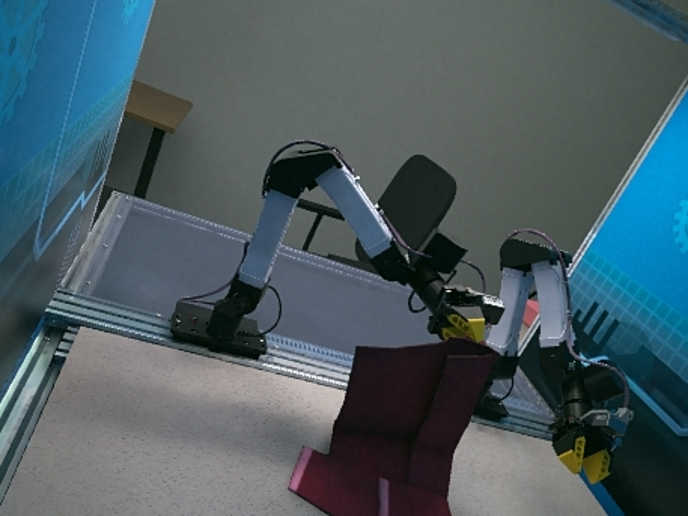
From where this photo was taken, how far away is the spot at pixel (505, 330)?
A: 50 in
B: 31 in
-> A
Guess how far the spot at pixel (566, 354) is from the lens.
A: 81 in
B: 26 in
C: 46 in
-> C
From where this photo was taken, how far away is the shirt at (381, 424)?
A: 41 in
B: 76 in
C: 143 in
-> A
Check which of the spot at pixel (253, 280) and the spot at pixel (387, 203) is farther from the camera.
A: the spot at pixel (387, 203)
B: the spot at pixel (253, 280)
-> A
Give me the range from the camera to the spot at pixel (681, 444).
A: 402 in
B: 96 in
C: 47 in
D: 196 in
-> C
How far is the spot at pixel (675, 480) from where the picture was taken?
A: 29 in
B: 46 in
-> B
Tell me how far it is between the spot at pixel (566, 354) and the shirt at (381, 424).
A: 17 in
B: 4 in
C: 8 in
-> A
